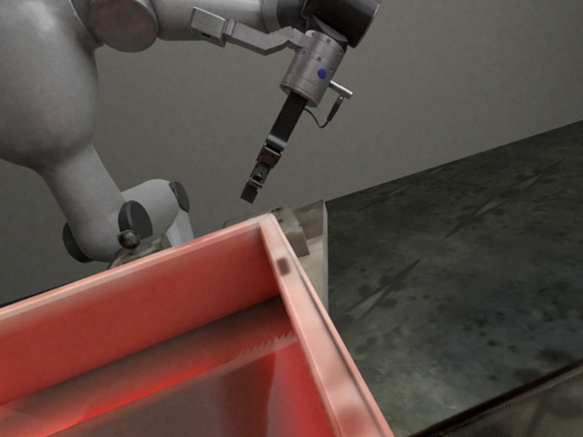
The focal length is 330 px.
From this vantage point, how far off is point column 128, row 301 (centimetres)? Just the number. 25.6
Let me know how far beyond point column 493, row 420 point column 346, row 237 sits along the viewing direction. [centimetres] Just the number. 115.6
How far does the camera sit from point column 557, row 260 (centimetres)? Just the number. 139.9
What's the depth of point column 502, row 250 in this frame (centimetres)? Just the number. 155.7
